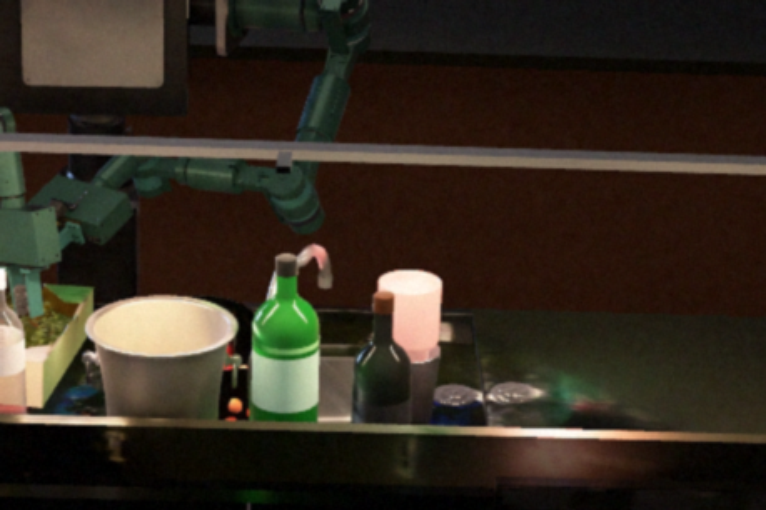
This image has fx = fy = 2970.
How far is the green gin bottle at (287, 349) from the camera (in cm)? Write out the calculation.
True size ≈ 9.8 cm
Opposite edges: (252, 349), (318, 349)
Size in the image = 318 - 252 = 66 px
Depth = focal length × true size / size in the image = 2970 × 9.8 / 66 = 441.0 cm
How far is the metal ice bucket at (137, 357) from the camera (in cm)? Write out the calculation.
True size ≈ 23.9 cm
Opposite edges: (81, 355), (241, 359)
Size in the image = √((241 - 81)² + (359 - 355)²) = 160 px
Depth = focal length × true size / size in the image = 2970 × 23.9 / 160 = 443.6 cm
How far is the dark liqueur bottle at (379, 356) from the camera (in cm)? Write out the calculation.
True size ≈ 8.2 cm
Opposite edges: (355, 356), (410, 358)
Size in the image = √((410 - 355)² + (358 - 356)²) = 55 px
Depth = focal length × true size / size in the image = 2970 × 8.2 / 55 = 442.8 cm
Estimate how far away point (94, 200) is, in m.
4.905
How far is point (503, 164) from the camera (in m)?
4.280
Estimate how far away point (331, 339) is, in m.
4.936
